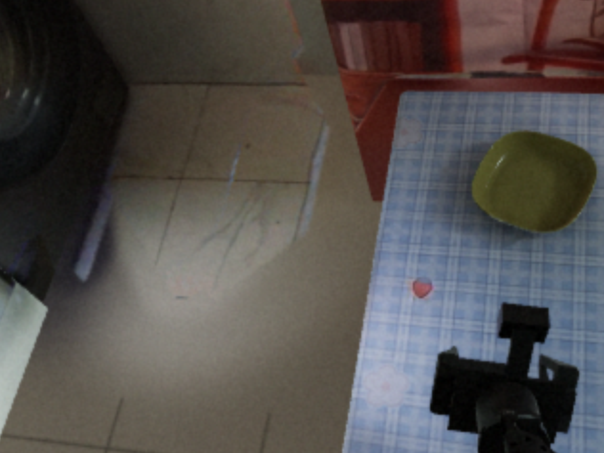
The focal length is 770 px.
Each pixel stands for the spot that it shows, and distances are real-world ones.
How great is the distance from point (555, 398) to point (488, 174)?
395 millimetres

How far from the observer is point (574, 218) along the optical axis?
94.3 cm

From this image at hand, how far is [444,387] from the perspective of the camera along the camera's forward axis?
0.744m

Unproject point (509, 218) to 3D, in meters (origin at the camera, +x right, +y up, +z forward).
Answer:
(0.271, 0.010, 0.994)

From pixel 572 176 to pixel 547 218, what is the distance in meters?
0.073

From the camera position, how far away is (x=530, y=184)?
1.014 meters

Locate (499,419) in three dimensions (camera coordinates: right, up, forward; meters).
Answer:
(0.169, -0.164, 0.645)

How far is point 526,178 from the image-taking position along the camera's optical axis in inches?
40.16

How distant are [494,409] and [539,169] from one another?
17.68 inches

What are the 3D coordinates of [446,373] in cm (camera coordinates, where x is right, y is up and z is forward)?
(13.9, -14.1, 73.2)

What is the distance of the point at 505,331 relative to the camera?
68.4cm

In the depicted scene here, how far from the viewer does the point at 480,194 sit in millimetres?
1015

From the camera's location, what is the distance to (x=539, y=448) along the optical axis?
23.47 inches

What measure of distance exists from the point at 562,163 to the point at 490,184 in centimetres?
10.0

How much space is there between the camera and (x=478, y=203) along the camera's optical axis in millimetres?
996

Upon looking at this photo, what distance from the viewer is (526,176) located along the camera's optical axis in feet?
3.352
